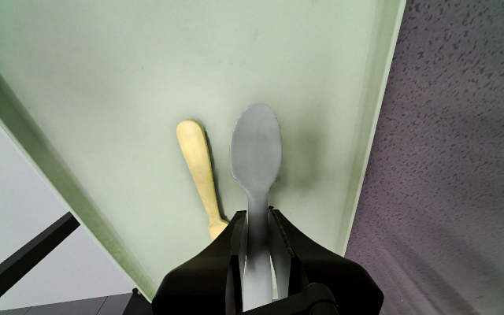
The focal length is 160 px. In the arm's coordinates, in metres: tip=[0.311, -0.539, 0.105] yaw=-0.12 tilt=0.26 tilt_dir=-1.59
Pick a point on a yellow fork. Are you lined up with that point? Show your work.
Yellow fork: pixel (194, 161)
Going straight down, the gripper lands at: (254, 188)
Error right in the picture ≈ -0.049 m
Error up in the picture ≈ 0.036 m
Picture right, in the arm's axes = (cos(yaw), sin(yaw)) = (cos(-0.12), sin(-0.12)) = (0.993, -0.120)
Picture up, in the arm's axes = (-sin(yaw), cos(yaw)) = (0.120, 0.993)
Move = error right × picture right + error up × picture up = -0.049 × (0.993, -0.120) + 0.036 × (0.120, 0.993) = (-0.044, 0.042) m
New position = tip + move = (0.311, -0.539) + (-0.044, 0.042) = (0.267, -0.497) m
Distance to move = √((-0.044)² + 0.042²) = 0.061 m
Lined up (within 0.02 m)? 0.061 ≥ 0.02, so no
